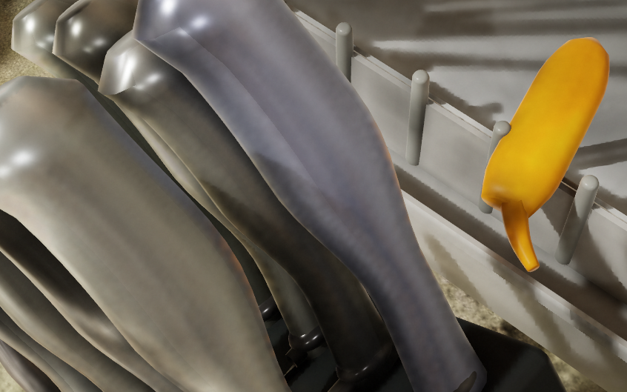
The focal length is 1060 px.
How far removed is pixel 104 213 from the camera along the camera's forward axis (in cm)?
18.6

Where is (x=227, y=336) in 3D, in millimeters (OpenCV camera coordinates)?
(-17, 27, 206)

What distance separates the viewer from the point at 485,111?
53.2 cm

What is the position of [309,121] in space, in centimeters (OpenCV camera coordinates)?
(-0.1, -1.5, 21.1)

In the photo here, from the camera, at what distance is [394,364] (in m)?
0.28

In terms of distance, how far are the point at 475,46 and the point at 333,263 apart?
1.038 feet

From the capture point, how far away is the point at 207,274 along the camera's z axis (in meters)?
0.20

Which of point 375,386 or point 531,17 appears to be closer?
point 375,386

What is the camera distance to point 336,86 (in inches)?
8.47

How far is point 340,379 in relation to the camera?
279 millimetres

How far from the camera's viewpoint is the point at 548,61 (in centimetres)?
44.0

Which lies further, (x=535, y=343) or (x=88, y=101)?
(x=535, y=343)

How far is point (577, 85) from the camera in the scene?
1.405 feet

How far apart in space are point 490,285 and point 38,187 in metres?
0.29

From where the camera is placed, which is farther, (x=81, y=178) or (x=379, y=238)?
(x=379, y=238)

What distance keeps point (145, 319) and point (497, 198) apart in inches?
9.27

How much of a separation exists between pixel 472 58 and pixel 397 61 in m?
0.04
